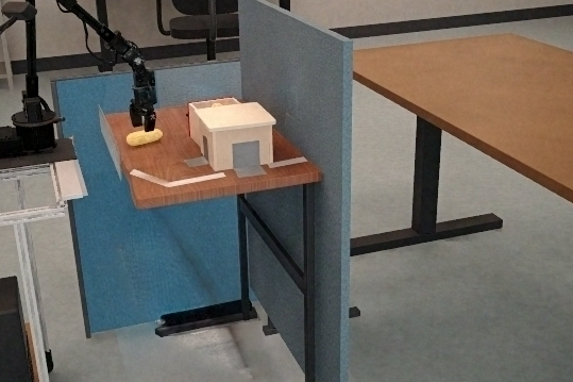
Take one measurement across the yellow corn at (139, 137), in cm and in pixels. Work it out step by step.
Real size ≈ 9.3 cm
Edges: (126, 140), (162, 133)
Apparent size = √((162 − 126)² + (140 − 133)²) = 37 px
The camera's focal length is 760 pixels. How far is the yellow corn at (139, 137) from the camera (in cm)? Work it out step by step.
Depth = focal length × real size / apparent size = 760 × 9.3 / 37 = 191.0 cm
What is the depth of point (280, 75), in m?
1.820
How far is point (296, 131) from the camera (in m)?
1.768
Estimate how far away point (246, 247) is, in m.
2.304
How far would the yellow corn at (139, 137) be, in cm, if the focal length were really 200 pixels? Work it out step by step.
Depth = focal length × real size / apparent size = 200 × 9.3 / 37 = 50.3 cm
